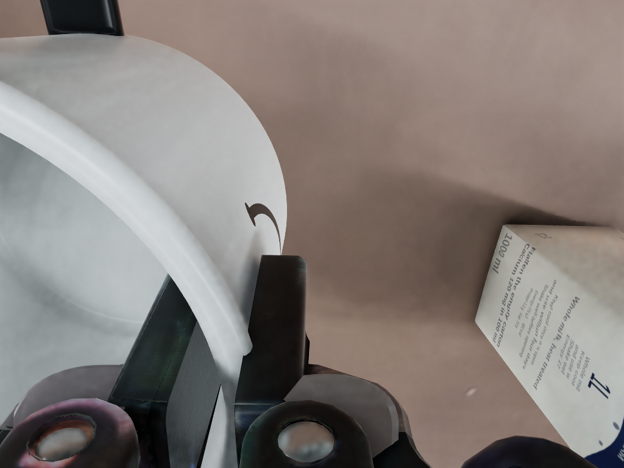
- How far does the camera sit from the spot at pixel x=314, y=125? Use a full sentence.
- From the viewpoint of this photo, the spot at pixel x=314, y=125 is 265 millimetres away.
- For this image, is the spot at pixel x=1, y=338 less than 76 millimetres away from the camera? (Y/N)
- N.
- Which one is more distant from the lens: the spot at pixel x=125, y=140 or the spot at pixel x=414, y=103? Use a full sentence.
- Comparing the spot at pixel x=414, y=103 and the spot at pixel x=125, y=140, the more distant object is the spot at pixel x=414, y=103.
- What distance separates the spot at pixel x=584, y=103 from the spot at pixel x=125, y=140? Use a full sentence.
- Between the spot at pixel x=584, y=103 and the spot at pixel x=125, y=140, the distance is 281 millimetres.
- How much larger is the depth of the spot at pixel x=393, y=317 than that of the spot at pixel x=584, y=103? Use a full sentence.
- From the viewpoint, the spot at pixel x=393, y=317 is farther than the spot at pixel x=584, y=103 by approximately 45 millimetres.
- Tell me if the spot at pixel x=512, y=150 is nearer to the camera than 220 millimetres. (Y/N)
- N.
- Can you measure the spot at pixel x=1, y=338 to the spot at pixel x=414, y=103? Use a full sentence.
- The Euclidean distance from the spot at pixel x=1, y=338 to the spot at pixel x=414, y=103 measures 208 millimetres.
